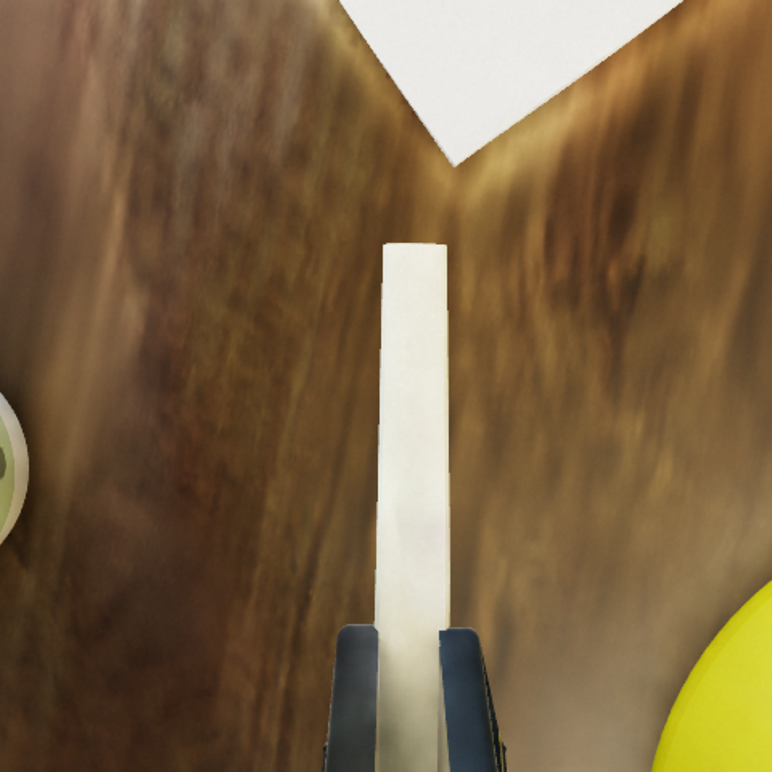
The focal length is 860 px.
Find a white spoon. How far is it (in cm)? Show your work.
Location: (402, 748)
Edge pixels: (377, 507), (448, 507)
Size in pixels = 448 - 377 = 71 px
Real size ~ 1.1 cm
Depth = focal length * real size / size in pixels = 860 * 1.1 / 71 = 13.3 cm
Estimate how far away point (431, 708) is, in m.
0.13
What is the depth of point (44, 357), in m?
0.22
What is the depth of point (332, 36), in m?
0.22
